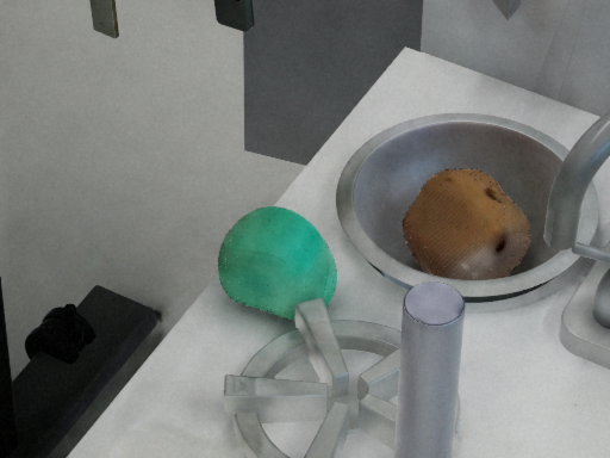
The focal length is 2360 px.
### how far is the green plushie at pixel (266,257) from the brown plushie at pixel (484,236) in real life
approx. 0.15 metres

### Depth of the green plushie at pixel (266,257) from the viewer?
approx. 1.39 metres

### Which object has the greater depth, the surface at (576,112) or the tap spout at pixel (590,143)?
the surface at (576,112)

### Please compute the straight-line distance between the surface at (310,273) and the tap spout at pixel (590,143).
approx. 0.19 metres

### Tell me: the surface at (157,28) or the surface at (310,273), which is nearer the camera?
the surface at (310,273)

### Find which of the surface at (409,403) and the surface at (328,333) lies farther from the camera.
the surface at (328,333)

